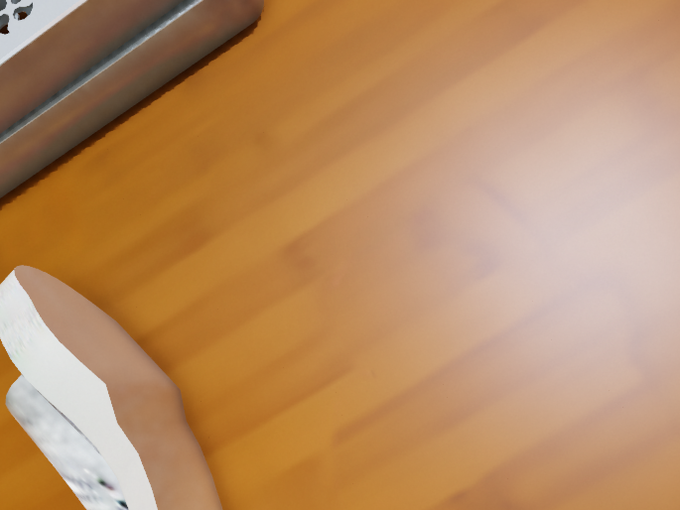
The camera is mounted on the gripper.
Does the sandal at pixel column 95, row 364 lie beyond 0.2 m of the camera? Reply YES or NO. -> YES.
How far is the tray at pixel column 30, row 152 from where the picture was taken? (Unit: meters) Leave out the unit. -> 0.388
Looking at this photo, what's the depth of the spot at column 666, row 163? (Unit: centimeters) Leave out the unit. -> 31.8
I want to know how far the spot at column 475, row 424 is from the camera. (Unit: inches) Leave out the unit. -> 12.6
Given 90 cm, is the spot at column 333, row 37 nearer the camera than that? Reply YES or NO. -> YES.
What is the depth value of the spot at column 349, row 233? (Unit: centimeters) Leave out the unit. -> 35.0
